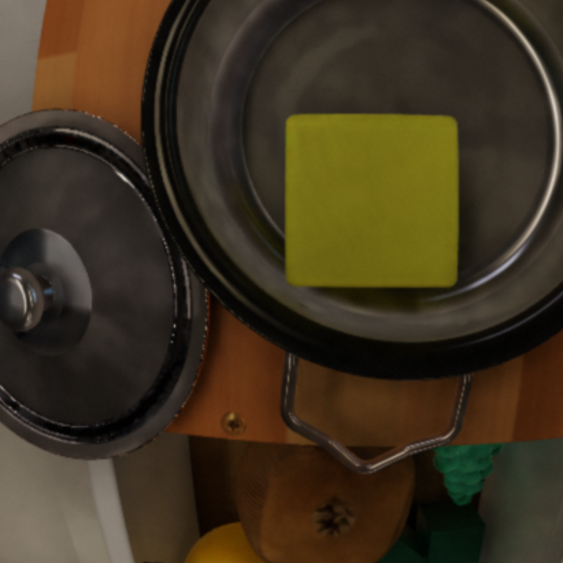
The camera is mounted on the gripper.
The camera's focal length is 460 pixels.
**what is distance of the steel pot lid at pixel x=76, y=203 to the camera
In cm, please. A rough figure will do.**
11

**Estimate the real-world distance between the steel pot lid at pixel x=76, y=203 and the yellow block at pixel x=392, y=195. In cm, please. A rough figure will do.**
8

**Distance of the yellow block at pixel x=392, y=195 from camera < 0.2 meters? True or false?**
True

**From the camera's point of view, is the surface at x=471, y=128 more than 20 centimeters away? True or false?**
False

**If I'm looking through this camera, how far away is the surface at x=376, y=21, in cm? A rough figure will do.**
10

